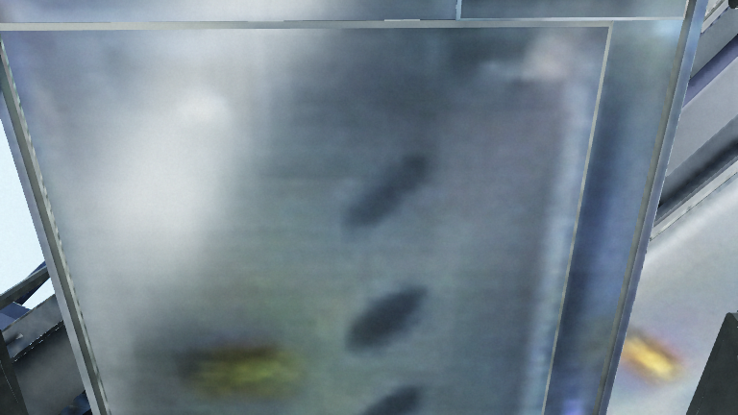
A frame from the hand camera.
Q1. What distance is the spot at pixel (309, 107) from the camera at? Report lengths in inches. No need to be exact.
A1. Approximately 3 inches.

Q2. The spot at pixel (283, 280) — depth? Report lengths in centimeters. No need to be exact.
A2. Approximately 8 centimeters.

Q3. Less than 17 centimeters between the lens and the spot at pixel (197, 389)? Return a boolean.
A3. True

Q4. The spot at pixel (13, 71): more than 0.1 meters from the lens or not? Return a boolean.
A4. False

